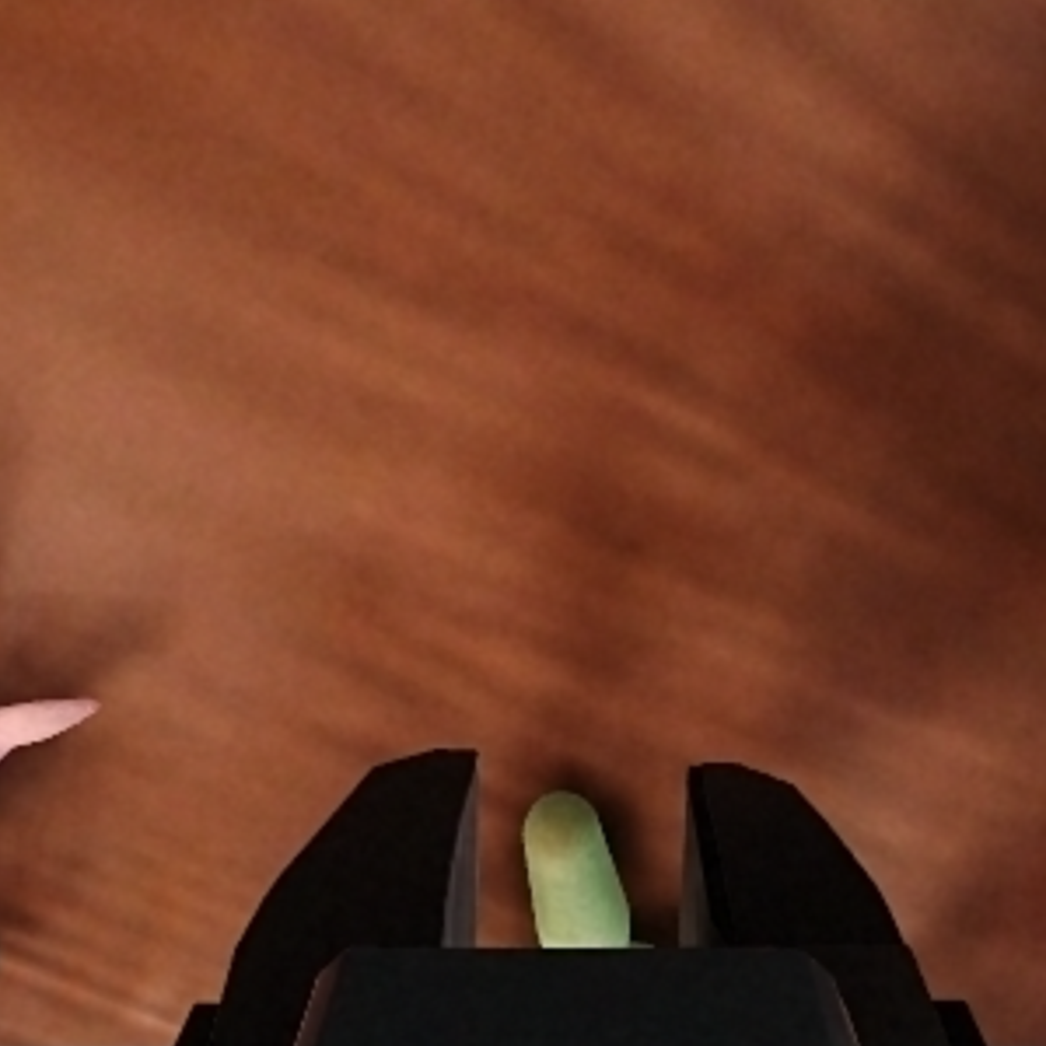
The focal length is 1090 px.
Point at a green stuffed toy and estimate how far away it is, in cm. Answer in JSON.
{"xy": [564, 886], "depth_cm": 14.3}
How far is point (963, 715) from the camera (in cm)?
14.9
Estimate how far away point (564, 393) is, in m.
0.13
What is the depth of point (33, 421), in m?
0.13
